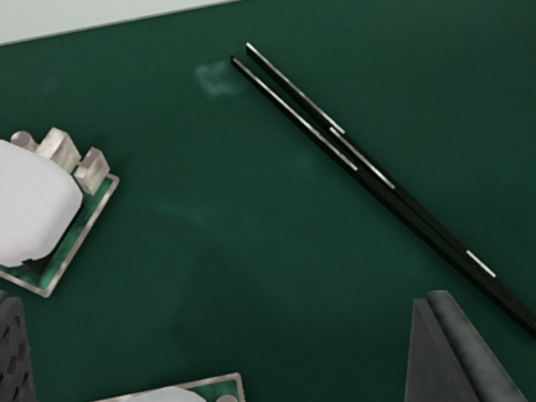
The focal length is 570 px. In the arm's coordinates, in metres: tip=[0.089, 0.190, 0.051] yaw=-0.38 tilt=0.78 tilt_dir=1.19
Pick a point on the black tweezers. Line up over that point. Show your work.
Black tweezers: pixel (389, 195)
Going straight down, the gripper lands at: (231, 390)
Offset right in the image ≈ 0.047 m
Offset up in the image ≈ 0.055 m
Image right, in the arm's axes = (cos(yaw), sin(yaw)) = (cos(-0.38), sin(-0.38)) = (0.929, -0.371)
Image up, in the arm's axes = (-sin(yaw), cos(yaw)) = (0.371, 0.929)
Move = offset right × image right + offset up × image up = 0.047 × (0.929, -0.371) + 0.055 × (0.371, 0.929) = (0.064, 0.034) m
Goal = tip + move = (0.089, 0.190) + (0.064, 0.034) = (0.153, 0.224) m
Length of the move = √(0.064² + 0.034²) = 0.072 m
Already lined up (within 0.02 m)? 0.072 ≥ 0.02, so no
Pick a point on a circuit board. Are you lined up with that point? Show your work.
Circuit board: pixel (24, 230)
Going straight down, the gripper lands at: (231, 390)
Offset right in the image ≈ -0.054 m
Offset up in the image ≈ 0.036 m
Image right, in the arm's axes = (cos(yaw), sin(yaw)) = (cos(-0.38), sin(-0.38)) = (0.929, -0.371)
Image up, in the arm's axes = (-sin(yaw), cos(yaw)) = (0.371, 0.929)
Move = offset right × image right + offset up × image up = -0.054 × (0.929, -0.371) + 0.036 × (0.371, 0.929) = (-0.037, 0.053) m
Goal = tip + move = (0.089, 0.190) + (-0.037, 0.053) = (0.052, 0.243) m
Length of the move = √((-0.037)² + 0.053²) = 0.065 m
Lined up (within 0.02 m)? 0.065 ≥ 0.02, so no
